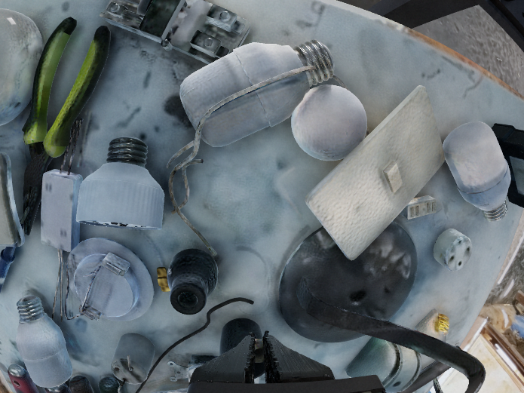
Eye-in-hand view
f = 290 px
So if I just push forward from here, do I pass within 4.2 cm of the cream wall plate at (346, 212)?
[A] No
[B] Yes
[A]

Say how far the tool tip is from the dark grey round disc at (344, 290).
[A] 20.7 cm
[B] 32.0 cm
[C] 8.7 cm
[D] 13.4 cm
[C]

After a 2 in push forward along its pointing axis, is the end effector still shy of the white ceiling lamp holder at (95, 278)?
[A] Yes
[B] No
[B]

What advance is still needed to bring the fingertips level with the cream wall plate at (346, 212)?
1.3 cm.

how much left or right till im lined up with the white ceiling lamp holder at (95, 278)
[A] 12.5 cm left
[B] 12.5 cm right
[A]

